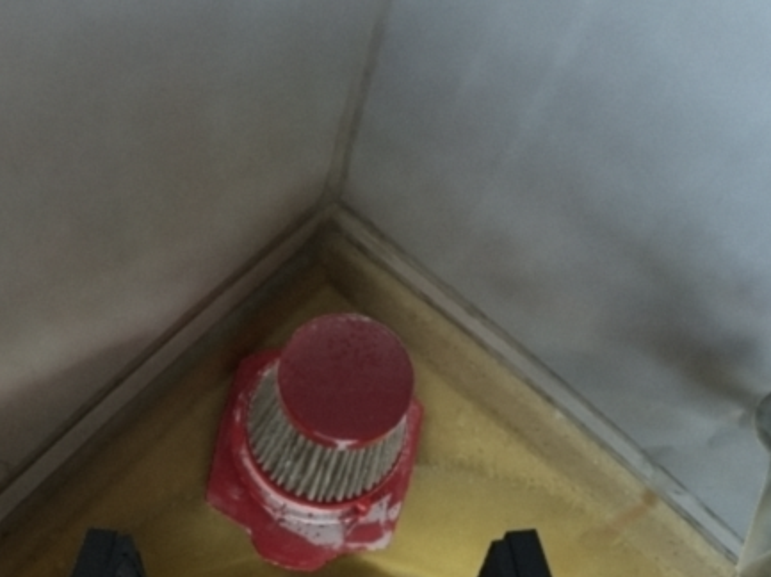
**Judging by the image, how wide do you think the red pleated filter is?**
9.8 cm

